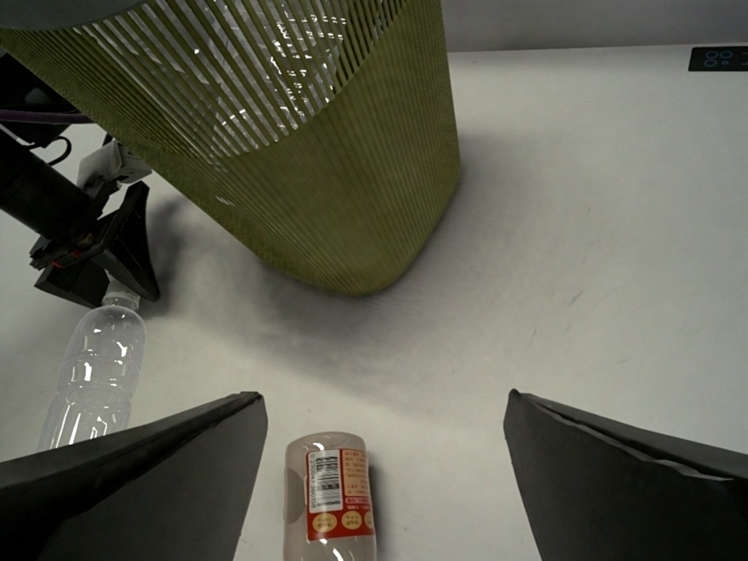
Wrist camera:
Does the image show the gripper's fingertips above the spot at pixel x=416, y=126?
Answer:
Nope.
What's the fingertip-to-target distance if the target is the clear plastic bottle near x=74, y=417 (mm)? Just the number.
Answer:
377
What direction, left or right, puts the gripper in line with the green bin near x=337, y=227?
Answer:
left
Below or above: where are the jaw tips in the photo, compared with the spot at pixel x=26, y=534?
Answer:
Above.
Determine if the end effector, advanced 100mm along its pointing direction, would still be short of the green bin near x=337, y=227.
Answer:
Yep.
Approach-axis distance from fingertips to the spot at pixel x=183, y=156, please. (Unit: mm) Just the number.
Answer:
186
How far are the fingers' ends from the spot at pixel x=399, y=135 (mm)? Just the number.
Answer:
245
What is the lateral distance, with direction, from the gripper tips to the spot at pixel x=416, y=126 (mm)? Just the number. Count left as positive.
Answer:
-28
